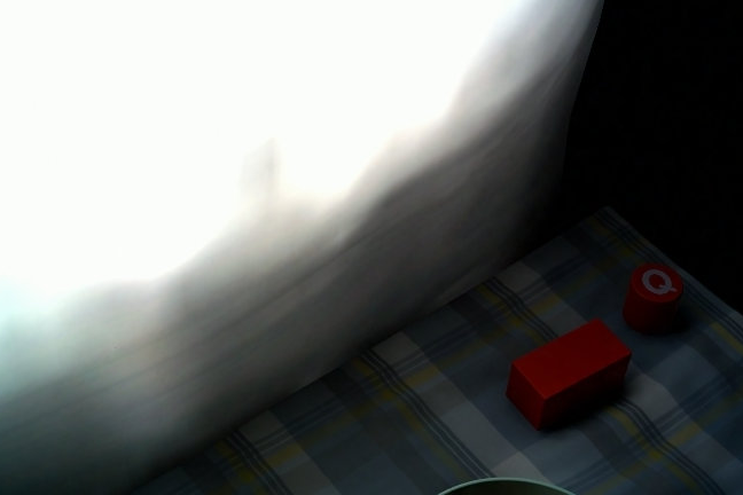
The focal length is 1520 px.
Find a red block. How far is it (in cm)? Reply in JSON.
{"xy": [542, 383], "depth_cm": 78.2}
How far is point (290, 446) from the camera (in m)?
0.78
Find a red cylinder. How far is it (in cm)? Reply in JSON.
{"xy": [654, 298], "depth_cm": 82.7}
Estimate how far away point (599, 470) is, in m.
0.78
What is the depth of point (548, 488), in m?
0.70
